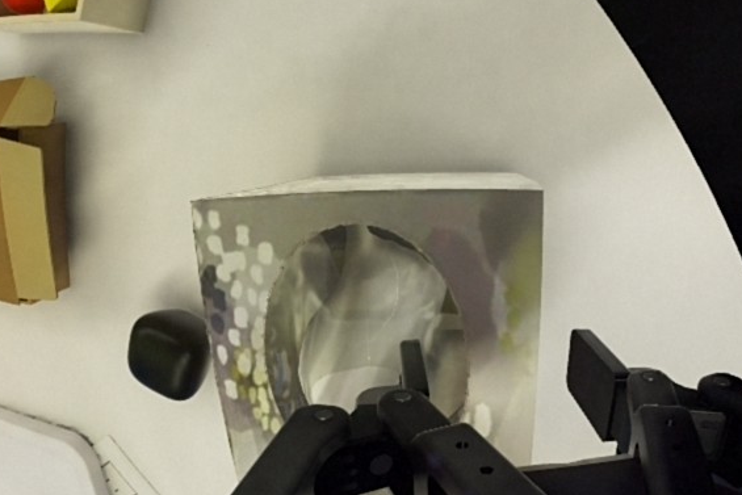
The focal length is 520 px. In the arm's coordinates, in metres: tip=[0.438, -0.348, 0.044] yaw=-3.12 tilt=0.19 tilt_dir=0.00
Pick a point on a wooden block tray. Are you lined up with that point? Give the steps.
Wooden block tray: pixel (108, 9)
Spot straight below the gripper: (494, 337)
Error right in the picture ≈ -0.204 m
Error up in the picture ≈ 0.165 m
Picture right, in the arm's axes = (cos(yaw), sin(yaw)) = (cos(-3.12), sin(-3.12)) = (-1.000, -0.022)
Picture up, in the arm's axes = (-sin(yaw), cos(yaw)) = (0.022, -1.000)
Move = error right × picture right + error up × picture up = -0.204 × (-1.000, -0.022) + 0.165 × (0.022, -1.000) = (0.208, -0.161) m
Goal = tip + move = (0.438, -0.348) + (0.208, -0.161) = (0.646, -0.509) m
Length of the move = √(0.208² + (-0.161)²) = 0.263 m
Lined up (within 0.02 m)? 0.263 ≥ 0.02, so no
